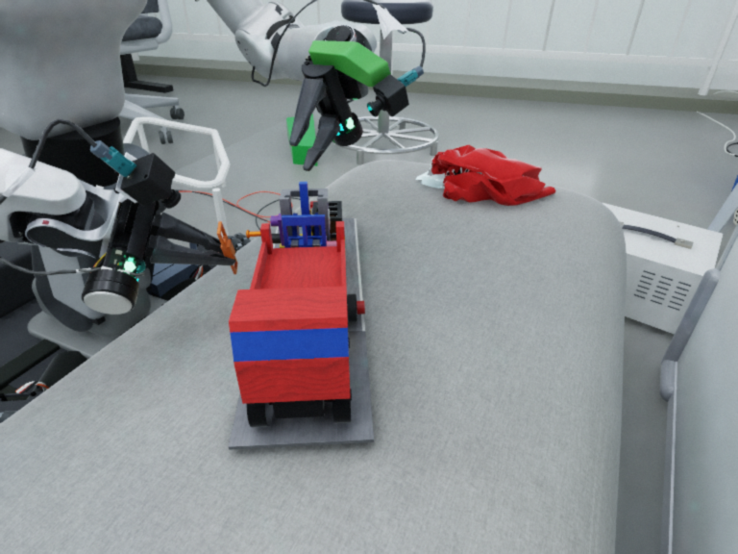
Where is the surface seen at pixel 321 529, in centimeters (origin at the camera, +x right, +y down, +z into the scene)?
(-3.4, 17.8, 33.3)

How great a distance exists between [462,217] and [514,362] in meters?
0.31

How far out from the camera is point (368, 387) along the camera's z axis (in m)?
0.43

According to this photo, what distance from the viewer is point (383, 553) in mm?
323

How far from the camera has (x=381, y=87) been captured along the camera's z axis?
52.4cm

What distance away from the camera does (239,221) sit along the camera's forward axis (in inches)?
60.23

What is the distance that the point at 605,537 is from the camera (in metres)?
0.39

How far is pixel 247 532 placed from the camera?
0.33 m

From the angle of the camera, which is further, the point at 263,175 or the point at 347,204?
the point at 263,175

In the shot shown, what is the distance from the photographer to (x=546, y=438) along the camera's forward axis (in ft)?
1.38

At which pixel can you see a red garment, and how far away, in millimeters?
(481, 182), 761 millimeters

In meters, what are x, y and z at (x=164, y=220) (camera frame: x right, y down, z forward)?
(-0.197, -0.054, 0.456)

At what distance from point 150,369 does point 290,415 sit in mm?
189

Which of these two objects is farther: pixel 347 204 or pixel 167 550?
pixel 347 204

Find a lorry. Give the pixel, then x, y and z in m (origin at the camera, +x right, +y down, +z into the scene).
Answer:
(287, 296), at (-0.059, 0.014, 0.341)

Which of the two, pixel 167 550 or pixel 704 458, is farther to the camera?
pixel 704 458

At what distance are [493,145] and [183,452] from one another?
2.08 meters

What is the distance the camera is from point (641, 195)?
68.54 inches

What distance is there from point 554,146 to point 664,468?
171.2cm
